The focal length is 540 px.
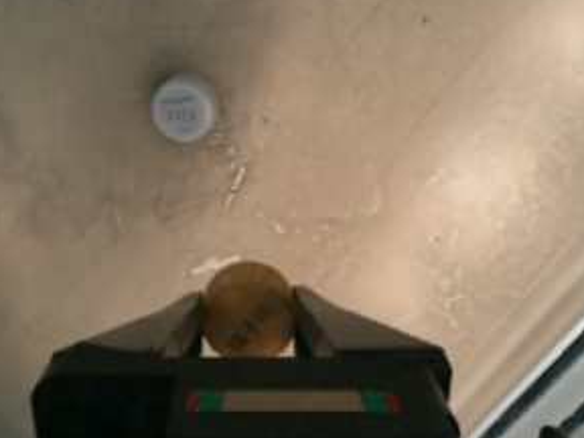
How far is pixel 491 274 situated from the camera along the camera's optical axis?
290mm

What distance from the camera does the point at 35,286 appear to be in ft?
1.08

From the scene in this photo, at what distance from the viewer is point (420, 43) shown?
243 millimetres

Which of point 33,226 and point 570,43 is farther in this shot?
point 33,226

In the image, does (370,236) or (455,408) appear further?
(455,408)

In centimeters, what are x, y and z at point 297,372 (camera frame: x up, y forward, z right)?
(-2.6, 9.5, 0.1)

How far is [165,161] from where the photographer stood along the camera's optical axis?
0.28 metres

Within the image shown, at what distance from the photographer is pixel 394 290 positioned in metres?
0.30

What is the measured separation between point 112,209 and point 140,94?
0.231ft

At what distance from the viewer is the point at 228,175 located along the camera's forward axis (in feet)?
0.92

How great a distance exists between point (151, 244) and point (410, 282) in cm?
14.5

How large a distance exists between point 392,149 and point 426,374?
180 millimetres

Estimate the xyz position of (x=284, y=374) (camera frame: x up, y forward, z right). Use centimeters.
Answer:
(-2.6, 9.4, -0.1)

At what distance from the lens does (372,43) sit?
245 mm

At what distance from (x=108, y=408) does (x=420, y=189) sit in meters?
0.21

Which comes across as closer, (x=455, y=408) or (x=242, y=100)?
(x=242, y=100)

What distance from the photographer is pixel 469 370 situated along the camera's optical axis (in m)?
0.32
